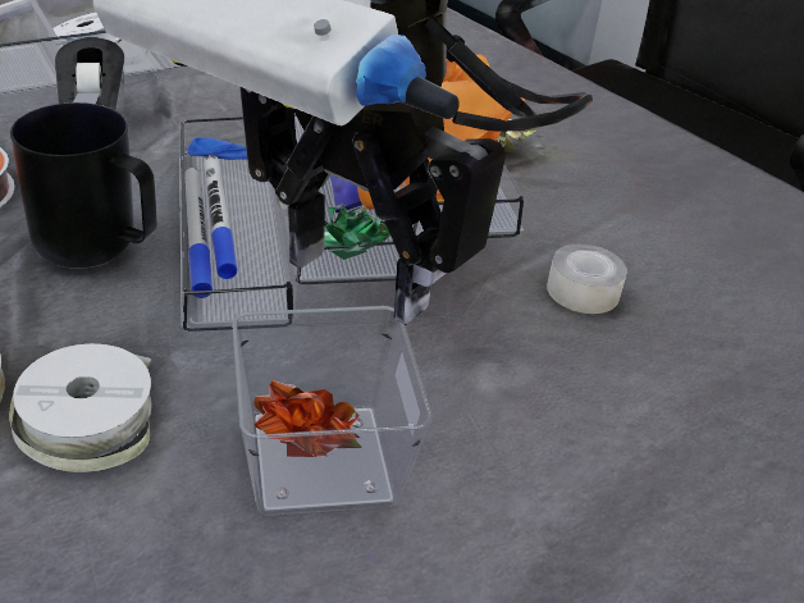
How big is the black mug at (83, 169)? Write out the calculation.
Physical size ~ 12.5 cm
Edges: (71, 102), (102, 264)
Size in pixels = sqrt((102 - 71)**2 + (264 - 102)**2) = 165 px
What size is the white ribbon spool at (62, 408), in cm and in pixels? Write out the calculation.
Physical size ~ 8.8 cm
Edges: (10, 408), (150, 408)
Size in pixels = 150 - 10 = 140 px
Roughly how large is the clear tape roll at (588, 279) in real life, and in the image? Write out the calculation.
Physical size ~ 5.2 cm
Edges: (550, 270), (622, 288)
Size in pixels = sqrt((622 - 550)**2 + (288 - 270)**2) = 74 px
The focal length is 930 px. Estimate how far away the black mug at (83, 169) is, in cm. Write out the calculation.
Depth = focal length * physical size / size in pixels = 930 * 12.5 / 165 = 70.5 cm
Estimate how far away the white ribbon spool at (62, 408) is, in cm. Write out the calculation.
Depth = focal length * physical size / size in pixels = 930 * 8.8 / 140 = 58.5 cm
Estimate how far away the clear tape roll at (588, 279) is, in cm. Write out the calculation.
Depth = focal length * physical size / size in pixels = 930 * 5.2 / 74 = 65.4 cm
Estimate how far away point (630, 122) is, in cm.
94.4
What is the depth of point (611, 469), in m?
0.562
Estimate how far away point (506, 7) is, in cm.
157.7
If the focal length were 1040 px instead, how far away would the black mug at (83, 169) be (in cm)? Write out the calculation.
Depth = focal length * physical size / size in pixels = 1040 * 12.5 / 165 = 78.8 cm
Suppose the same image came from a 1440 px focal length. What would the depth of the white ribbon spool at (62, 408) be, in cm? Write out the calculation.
Depth = focal length * physical size / size in pixels = 1440 * 8.8 / 140 = 90.5 cm
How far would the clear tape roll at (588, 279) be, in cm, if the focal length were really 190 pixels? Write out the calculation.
Depth = focal length * physical size / size in pixels = 190 * 5.2 / 74 = 13.4 cm
